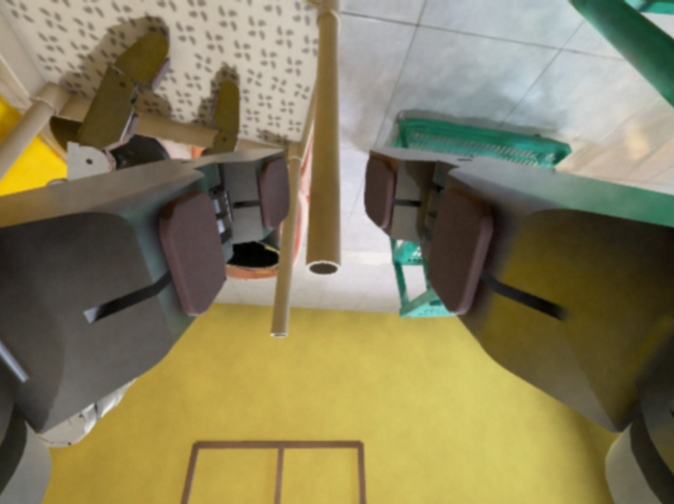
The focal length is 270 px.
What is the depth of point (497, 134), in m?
0.881
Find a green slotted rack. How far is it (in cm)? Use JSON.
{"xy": [515, 142], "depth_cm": 88.9}
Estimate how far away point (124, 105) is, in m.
0.258
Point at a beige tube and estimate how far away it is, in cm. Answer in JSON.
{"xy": [326, 119], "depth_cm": 16.4}
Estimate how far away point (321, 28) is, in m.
0.223
